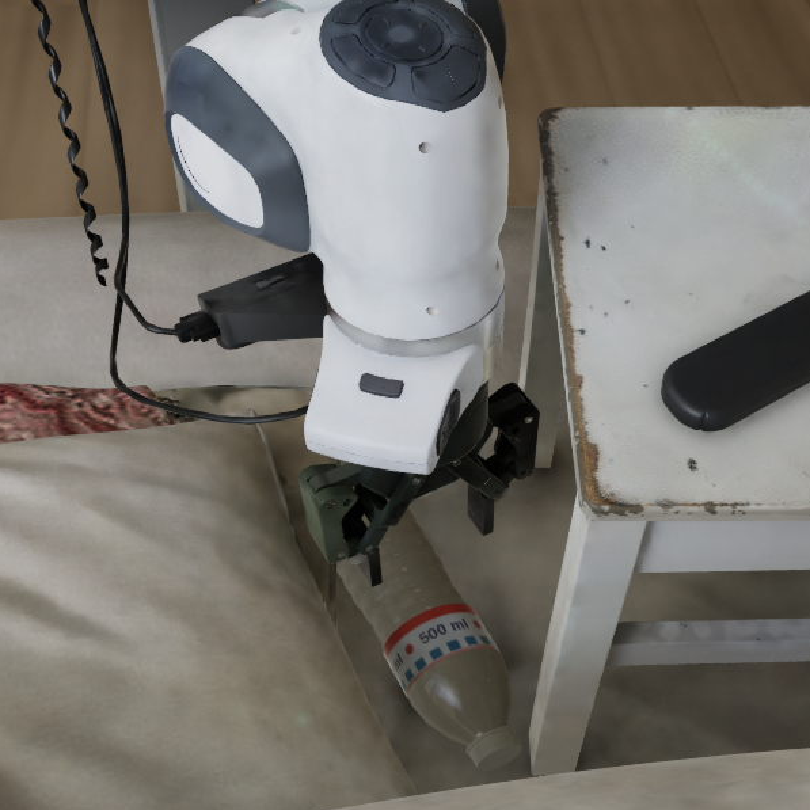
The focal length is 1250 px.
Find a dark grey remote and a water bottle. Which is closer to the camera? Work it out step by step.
Dark grey remote: pixel (723, 369), depth ≈ 55.5 cm
Water bottle: pixel (426, 661), depth ≈ 74.2 cm
Compare the depths: 55.5 < 74.2
Closer to the camera: dark grey remote
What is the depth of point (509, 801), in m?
0.406
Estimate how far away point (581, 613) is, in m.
0.601
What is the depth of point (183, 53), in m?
0.568
